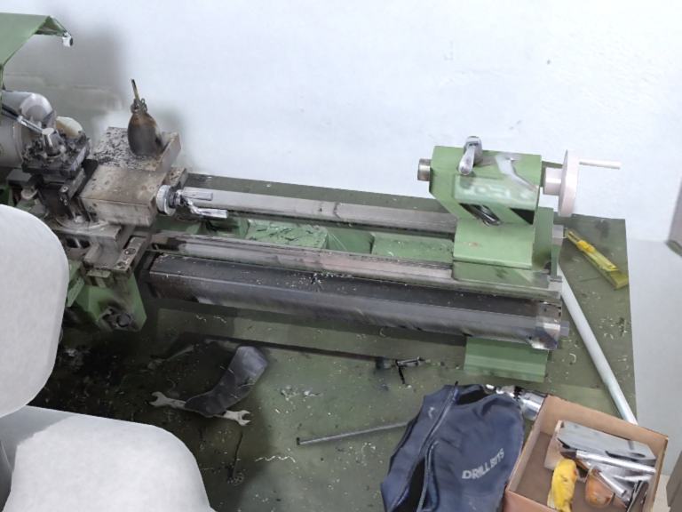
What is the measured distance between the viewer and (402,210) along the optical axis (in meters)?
1.114

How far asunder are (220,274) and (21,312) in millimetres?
649

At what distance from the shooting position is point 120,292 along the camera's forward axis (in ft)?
3.462

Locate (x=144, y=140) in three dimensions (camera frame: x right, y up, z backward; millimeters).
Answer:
(-272, 160, -1131)

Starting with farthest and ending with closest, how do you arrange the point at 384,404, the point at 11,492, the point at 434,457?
the point at 384,404
the point at 434,457
the point at 11,492

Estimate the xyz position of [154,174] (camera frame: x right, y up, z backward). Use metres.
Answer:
(-0.240, 0.105, -1.053)

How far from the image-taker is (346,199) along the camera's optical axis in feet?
4.624

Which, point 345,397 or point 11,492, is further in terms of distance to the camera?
point 345,397

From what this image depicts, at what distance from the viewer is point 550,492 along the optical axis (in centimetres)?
98.2

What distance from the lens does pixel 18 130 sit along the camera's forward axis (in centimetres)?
105.7

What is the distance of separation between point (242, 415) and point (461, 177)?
0.424 m

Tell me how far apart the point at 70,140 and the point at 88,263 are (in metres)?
0.160

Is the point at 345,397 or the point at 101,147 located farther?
the point at 101,147

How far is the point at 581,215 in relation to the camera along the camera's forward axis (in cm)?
135.6

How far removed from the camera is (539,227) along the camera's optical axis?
3.397 ft

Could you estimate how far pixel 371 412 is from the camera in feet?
3.555

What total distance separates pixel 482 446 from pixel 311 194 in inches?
23.08

